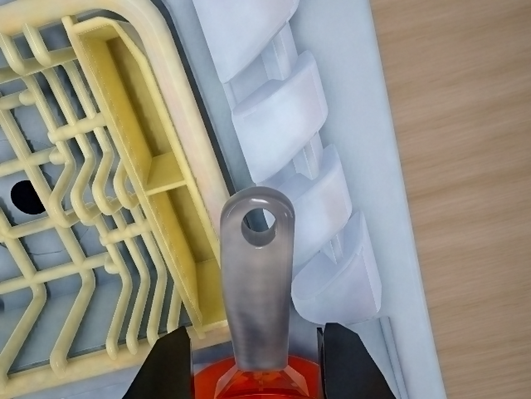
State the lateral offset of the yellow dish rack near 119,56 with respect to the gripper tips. 5.0 centimeters left
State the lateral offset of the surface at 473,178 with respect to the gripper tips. 11.3 centimeters right
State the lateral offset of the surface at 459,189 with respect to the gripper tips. 10.6 centimeters right
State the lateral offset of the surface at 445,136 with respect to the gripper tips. 9.5 centimeters right
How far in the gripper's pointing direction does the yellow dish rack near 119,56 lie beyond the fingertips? about 7.6 centimeters
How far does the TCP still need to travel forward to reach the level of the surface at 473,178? about 12.5 centimeters
